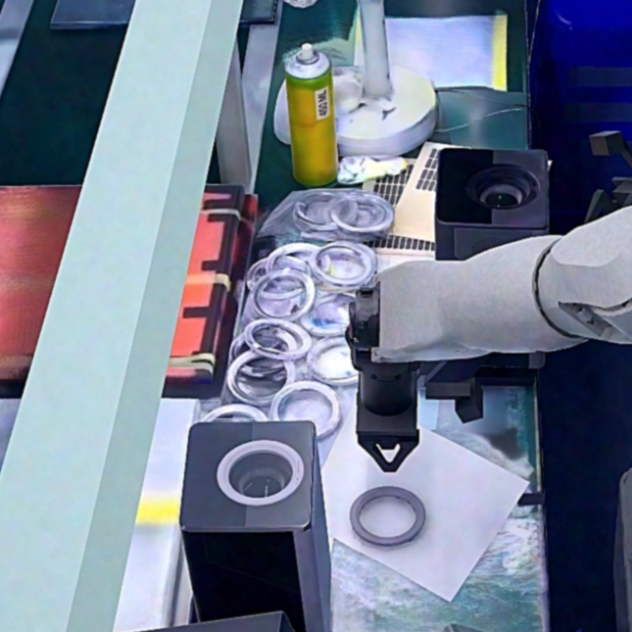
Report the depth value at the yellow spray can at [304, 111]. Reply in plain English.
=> 2.47 meters from the camera.
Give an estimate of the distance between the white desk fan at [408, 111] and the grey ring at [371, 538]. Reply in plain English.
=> 0.77 meters
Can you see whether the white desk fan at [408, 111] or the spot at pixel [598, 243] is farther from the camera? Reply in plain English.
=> The more distant is the white desk fan at [408, 111].
